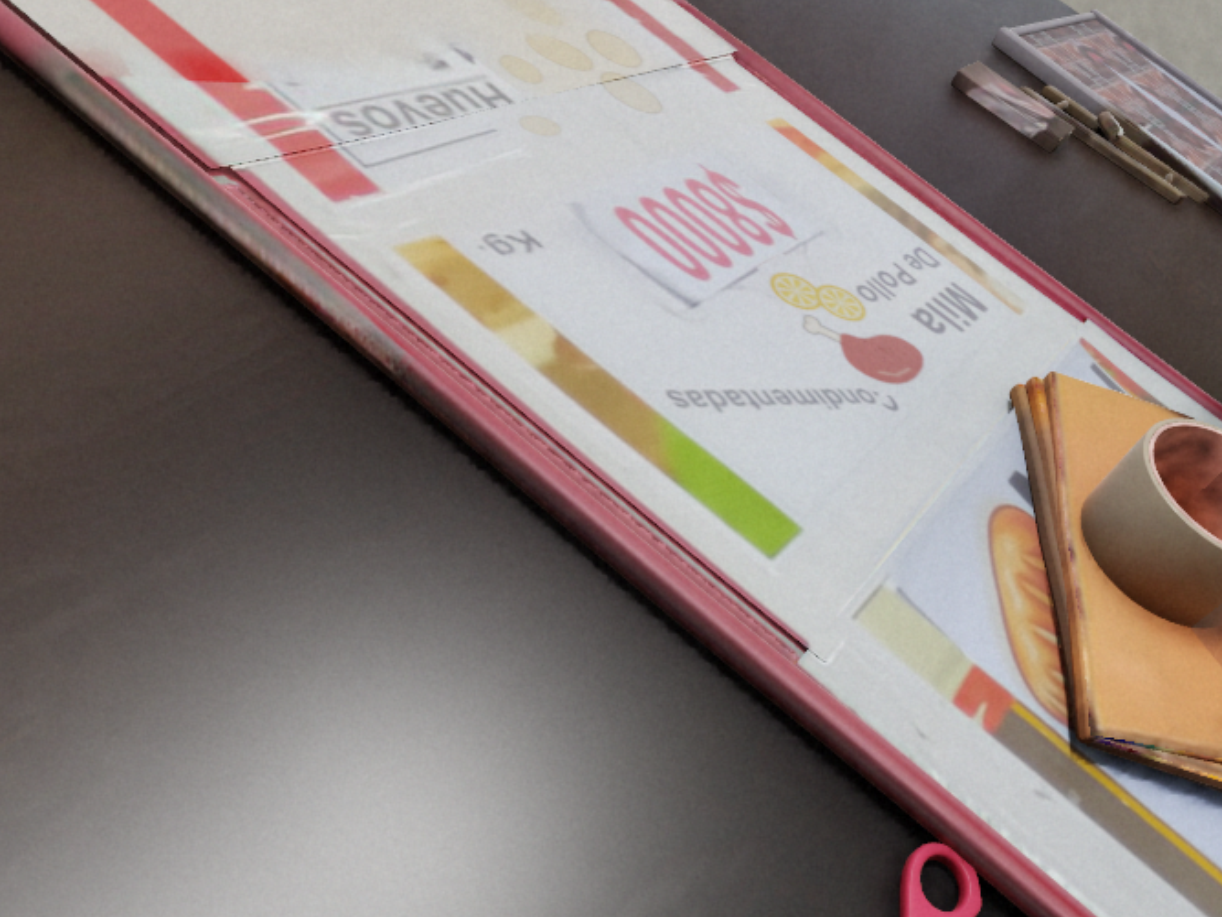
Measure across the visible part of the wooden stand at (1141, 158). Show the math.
Physical span ≈ 19.2 cm
Endpoints: (1042, 89), (1203, 202)
Span in the image = sqrt((1203 - 1042)^2 + (202 - 89)^2) = 197 px
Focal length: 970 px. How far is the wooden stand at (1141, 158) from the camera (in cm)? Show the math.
Distance = focal length * physical span / span in the image = 970 * 19.2 / 197 = 94.5 cm
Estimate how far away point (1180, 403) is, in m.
0.634
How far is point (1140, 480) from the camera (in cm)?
41.9
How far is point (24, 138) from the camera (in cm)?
38.9
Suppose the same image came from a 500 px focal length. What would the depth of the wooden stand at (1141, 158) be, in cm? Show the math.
Distance = focal length * physical span / span in the image = 500 * 19.2 / 197 = 48.7 cm
